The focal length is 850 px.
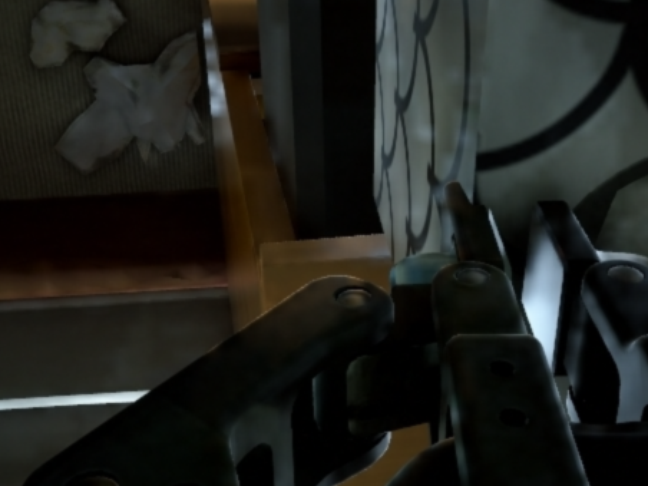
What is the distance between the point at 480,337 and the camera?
0.340ft

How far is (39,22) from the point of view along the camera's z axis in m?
0.998

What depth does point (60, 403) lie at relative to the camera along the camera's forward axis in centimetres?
102.6

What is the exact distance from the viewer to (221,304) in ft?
3.971

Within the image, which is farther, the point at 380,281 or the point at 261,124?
the point at 261,124

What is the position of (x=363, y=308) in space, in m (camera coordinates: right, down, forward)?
(0.006, 0.009, 0.118)

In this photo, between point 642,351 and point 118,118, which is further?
point 118,118

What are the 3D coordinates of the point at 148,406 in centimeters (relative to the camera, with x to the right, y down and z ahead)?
(-2.1, 1.9, 10.0)

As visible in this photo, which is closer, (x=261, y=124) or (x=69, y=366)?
(x=261, y=124)

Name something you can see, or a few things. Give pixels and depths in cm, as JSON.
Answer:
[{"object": "larger crumpled tissue", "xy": [95, 135], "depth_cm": 106.7}, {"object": "smaller crumpled tissue", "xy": [50, 33], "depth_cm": 99.1}]

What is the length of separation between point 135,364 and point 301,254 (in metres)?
0.829

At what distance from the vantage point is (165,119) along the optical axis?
102.8 cm

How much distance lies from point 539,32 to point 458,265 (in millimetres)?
43

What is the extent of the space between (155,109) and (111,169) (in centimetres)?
13.6

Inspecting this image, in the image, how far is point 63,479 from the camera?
0.293 feet

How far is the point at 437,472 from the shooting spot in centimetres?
9.2

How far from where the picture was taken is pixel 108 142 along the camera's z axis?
42.28 inches

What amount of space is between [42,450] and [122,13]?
51.3 centimetres
